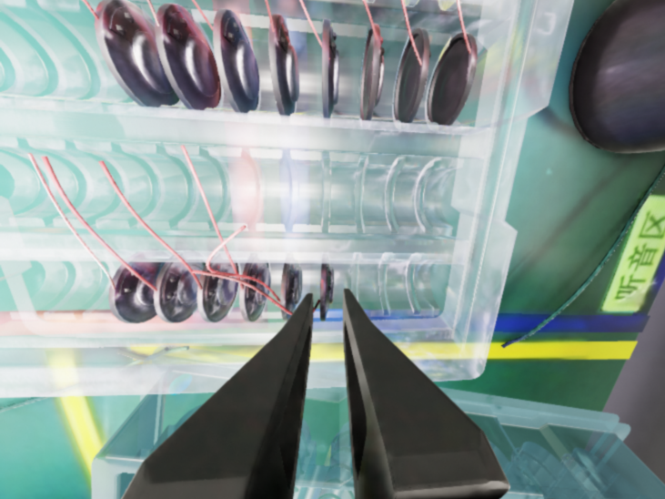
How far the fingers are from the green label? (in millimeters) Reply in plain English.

My estimate: 253 millimeters.

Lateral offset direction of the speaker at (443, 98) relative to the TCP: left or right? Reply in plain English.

My answer: right.

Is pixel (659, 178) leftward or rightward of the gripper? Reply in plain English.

Should be right.

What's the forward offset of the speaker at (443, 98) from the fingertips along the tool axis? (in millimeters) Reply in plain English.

Estimated 38 millimeters.

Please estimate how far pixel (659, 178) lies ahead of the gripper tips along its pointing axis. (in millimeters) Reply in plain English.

50 millimeters.

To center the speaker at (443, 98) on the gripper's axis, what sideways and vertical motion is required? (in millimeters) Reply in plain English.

Move 62 millimeters right and 95 millimeters up.

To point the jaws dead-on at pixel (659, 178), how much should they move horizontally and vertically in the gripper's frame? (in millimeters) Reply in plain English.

The gripper should go 235 millimeters right and 48 millimeters up.

